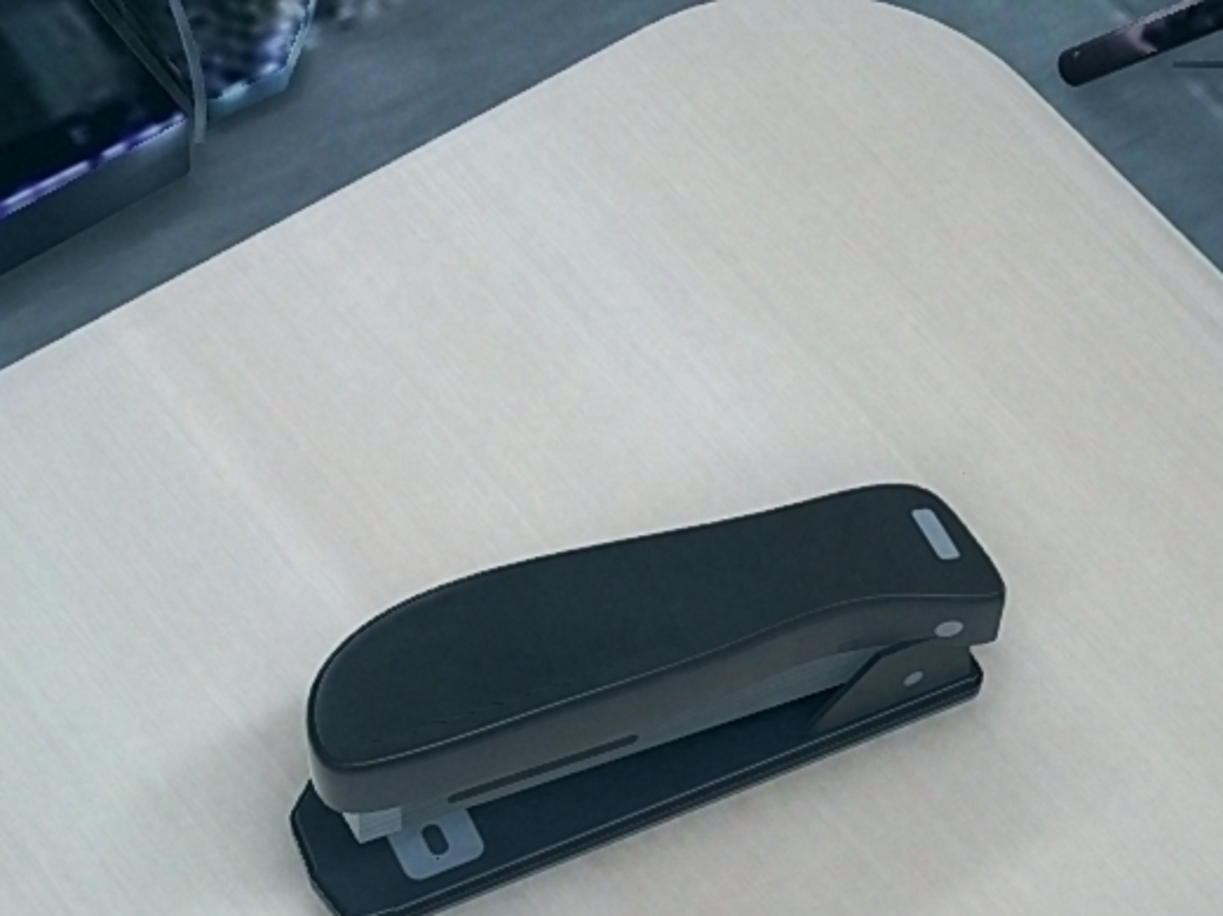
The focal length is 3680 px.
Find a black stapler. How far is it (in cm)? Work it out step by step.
Pixel: (451, 731)
Edges: (293, 807), (973, 536)
Apparent size = sqrt((973 - 293)**2 + (807 - 536)**2) = 732 px
Physical size ~ 12.2 cm
Depth = focal length * physical size / apparent size = 3680 * 12.2 / 732 = 61.3 cm
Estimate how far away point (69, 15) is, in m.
1.627
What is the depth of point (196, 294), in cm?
67.9
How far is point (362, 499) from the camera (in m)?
0.655
